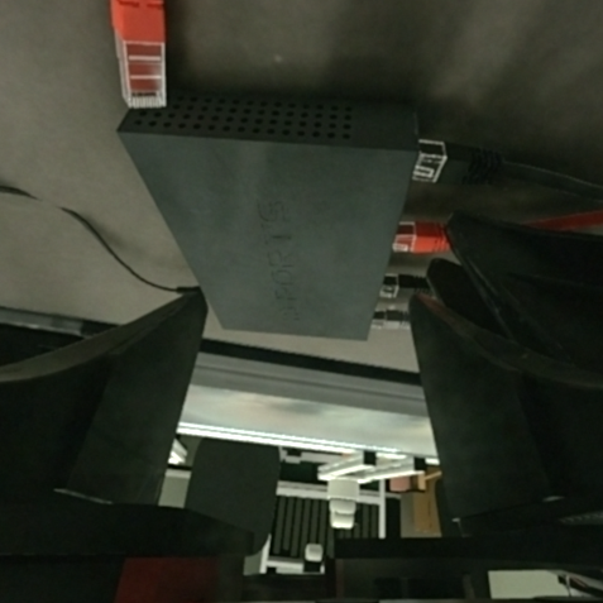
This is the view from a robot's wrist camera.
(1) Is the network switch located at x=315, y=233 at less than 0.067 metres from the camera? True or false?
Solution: false
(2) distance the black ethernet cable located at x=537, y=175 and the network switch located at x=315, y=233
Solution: I'd say 0.087 metres.
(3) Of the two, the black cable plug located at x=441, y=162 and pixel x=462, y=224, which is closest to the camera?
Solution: The black cable plug located at x=441, y=162, I think.
